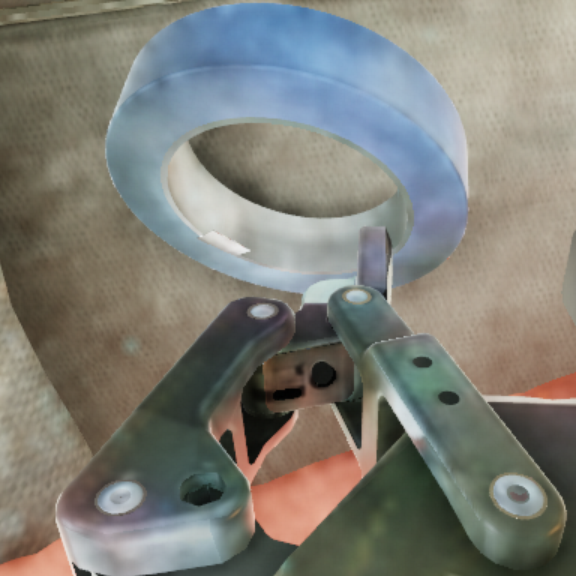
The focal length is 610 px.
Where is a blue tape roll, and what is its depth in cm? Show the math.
Location: (422, 152)
Edge pixels: (121, 92), (467, 207)
Apparent size = √((467 - 121)² + (207 - 92)²) = 365 px
Actual size ≈ 9.6 cm
Distance = focal length · actual size / apparent size = 610 · 9.6 / 365 = 16.0 cm
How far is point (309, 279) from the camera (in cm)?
22.5
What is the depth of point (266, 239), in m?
0.224
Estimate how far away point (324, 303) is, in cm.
13.1
